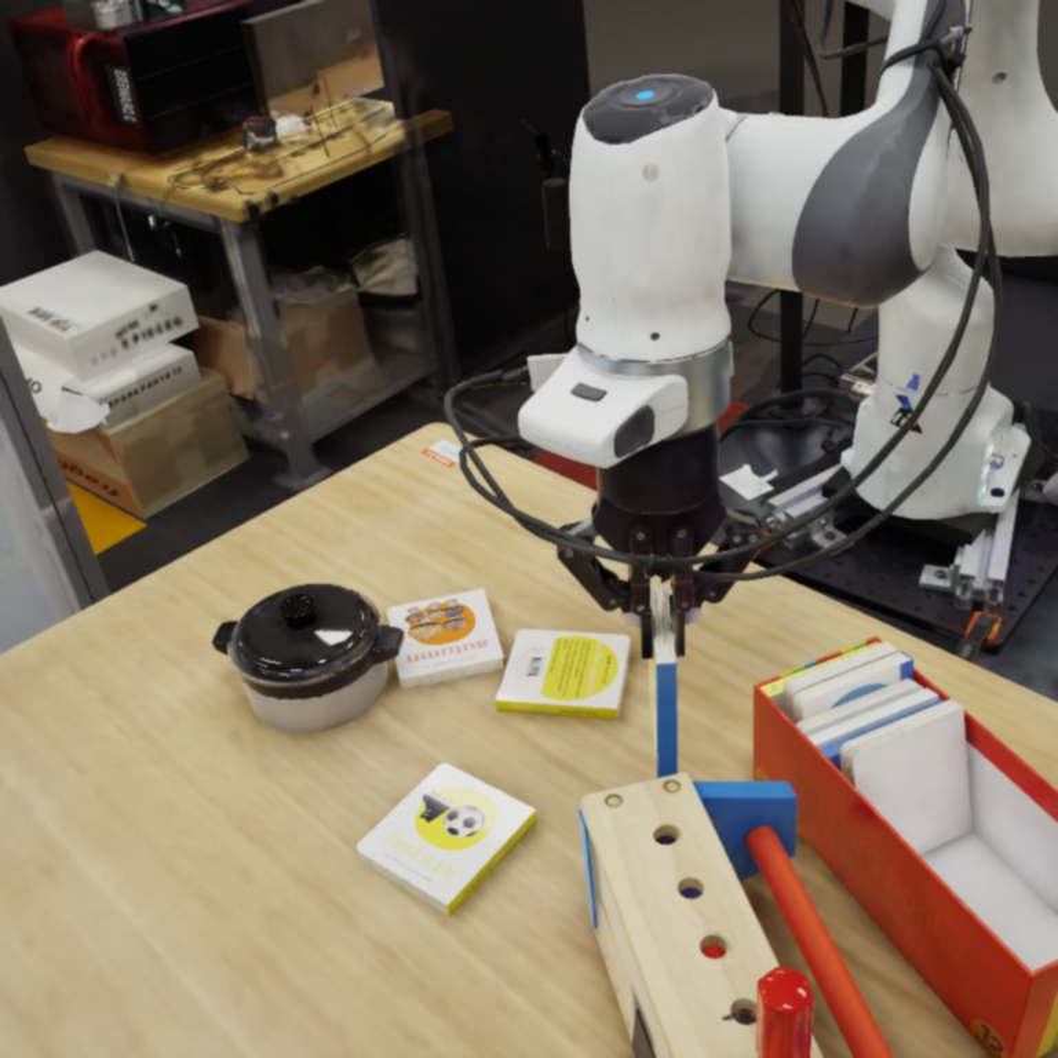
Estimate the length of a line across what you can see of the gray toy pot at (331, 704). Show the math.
True span ≈ 11.3 cm
Opposite edges: (255, 712), (386, 666)
Apparent span = √((386 - 255)² + (712 - 666)²) = 139 px
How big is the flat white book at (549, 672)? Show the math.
True span ≈ 10.0 cm
Opposite edges: (505, 669), (625, 678)
Apparent span = √((625 - 505)² + (678 - 669)²) = 120 px
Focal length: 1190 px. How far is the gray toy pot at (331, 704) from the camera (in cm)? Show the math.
Depth = focal length × true span / apparent span = 1190 × 11.3 / 139 = 96.7 cm
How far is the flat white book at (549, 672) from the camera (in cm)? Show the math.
Depth = focal length × true span / apparent span = 1190 × 10.0 / 120 = 99.2 cm
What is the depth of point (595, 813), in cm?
71.9
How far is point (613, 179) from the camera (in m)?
0.601
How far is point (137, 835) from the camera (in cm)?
89.9
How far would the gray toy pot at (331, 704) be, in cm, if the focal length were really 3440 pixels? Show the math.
Depth = focal length × true span / apparent span = 3440 × 11.3 / 139 = 279.7 cm
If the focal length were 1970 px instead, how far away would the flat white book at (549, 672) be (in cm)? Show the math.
Depth = focal length × true span / apparent span = 1970 × 10.0 / 120 = 164.2 cm
